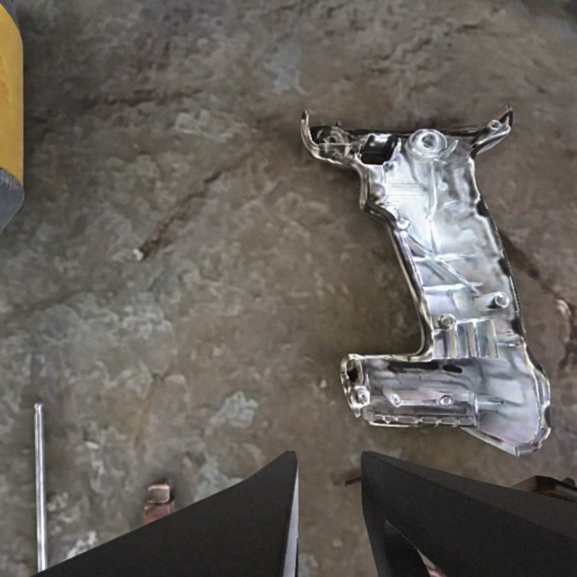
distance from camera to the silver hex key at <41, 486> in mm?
123
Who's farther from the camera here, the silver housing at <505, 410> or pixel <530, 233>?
pixel <530, 233>
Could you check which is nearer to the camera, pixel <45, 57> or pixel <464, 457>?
pixel <464, 457>
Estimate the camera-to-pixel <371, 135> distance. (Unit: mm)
122
